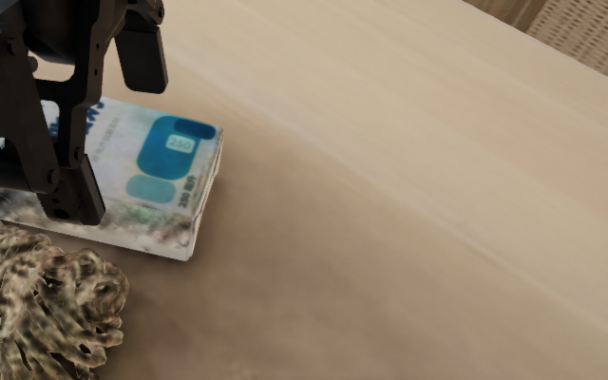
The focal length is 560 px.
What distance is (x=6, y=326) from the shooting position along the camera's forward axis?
0.703ft

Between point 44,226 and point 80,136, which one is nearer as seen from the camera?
point 80,136

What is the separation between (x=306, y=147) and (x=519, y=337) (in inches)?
6.48

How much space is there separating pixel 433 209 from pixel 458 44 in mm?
194

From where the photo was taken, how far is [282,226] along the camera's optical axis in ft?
1.016

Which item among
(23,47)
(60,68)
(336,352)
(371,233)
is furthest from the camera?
(60,68)

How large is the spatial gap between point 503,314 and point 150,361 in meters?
0.186

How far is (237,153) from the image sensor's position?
1.106 feet

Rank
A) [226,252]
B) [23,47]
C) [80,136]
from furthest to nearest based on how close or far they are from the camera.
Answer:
[226,252] > [80,136] > [23,47]

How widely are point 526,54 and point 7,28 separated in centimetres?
43.9

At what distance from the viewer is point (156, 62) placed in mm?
286

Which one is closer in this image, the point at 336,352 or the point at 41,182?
the point at 41,182

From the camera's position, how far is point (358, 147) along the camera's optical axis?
0.364 metres

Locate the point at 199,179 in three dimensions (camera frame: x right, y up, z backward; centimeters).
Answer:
(-5.0, 0.5, -26.7)

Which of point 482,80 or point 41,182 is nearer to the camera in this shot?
point 41,182

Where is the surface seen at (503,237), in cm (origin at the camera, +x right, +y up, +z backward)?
(12.2, -2.9, -34.2)

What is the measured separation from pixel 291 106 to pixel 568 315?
211 mm

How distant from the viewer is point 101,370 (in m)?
0.239

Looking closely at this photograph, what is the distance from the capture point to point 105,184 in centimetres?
25.3

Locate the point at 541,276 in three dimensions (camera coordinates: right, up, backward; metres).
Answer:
(0.140, -0.051, -0.328)

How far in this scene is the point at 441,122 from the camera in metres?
0.400

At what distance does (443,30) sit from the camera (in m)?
0.481

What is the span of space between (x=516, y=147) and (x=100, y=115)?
282 mm
